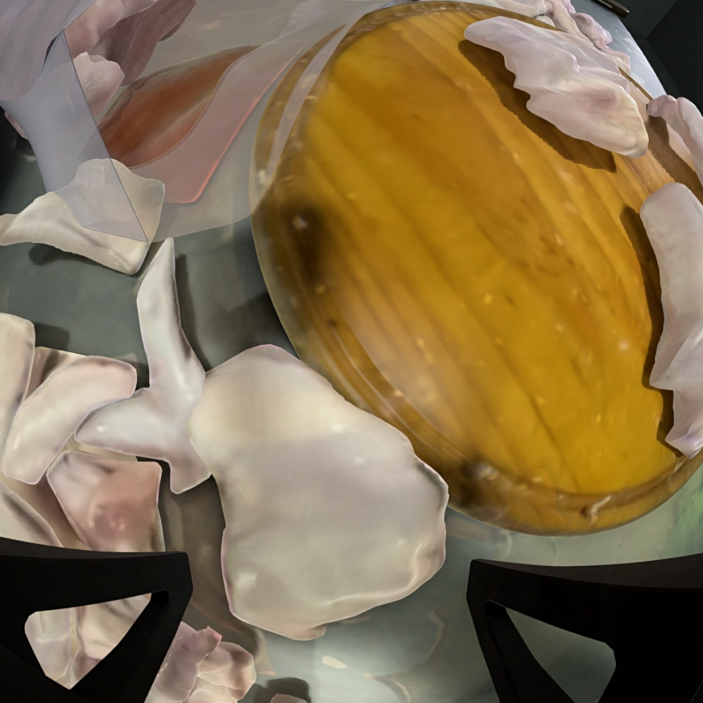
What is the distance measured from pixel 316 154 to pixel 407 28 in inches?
4.01

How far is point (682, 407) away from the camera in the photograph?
9.2cm

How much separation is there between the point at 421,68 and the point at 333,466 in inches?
6.35

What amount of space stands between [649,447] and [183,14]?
30.6cm

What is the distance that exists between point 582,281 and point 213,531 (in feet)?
0.553

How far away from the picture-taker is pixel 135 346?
12.0cm

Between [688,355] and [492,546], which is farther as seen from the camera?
[492,546]

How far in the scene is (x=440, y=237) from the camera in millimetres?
105

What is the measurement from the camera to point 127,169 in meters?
0.098

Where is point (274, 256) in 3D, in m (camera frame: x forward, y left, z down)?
(0.103, 0.024, -0.029)

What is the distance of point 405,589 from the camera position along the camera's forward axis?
82mm

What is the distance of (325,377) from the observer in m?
0.101

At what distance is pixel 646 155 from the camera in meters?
0.117

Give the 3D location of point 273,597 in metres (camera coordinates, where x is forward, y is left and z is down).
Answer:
(0.089, 0.025, 0.078)

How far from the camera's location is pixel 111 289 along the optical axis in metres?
0.122

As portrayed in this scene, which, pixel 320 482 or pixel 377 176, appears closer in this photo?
pixel 320 482
